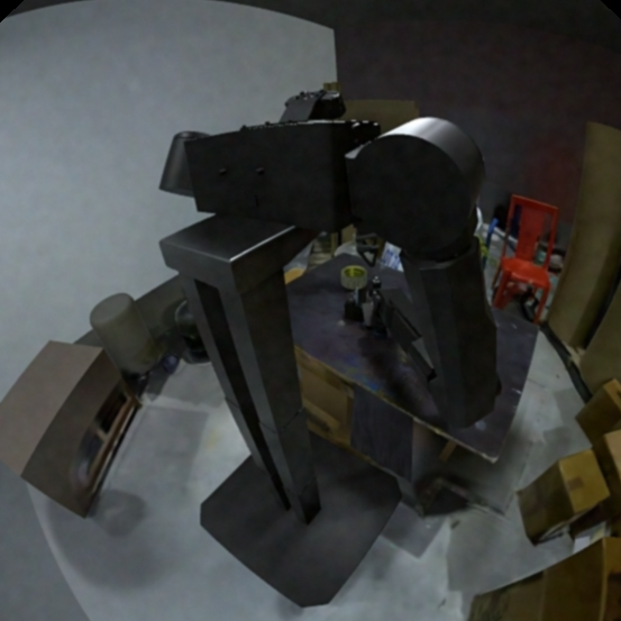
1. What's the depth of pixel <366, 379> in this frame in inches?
about 29.9 inches
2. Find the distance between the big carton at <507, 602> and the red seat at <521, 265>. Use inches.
about 88.0 inches
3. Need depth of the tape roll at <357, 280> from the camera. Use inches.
about 42.7 inches
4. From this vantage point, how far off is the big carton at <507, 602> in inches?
about 18.4 inches
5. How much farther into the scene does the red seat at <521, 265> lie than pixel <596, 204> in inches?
about 33.5 inches
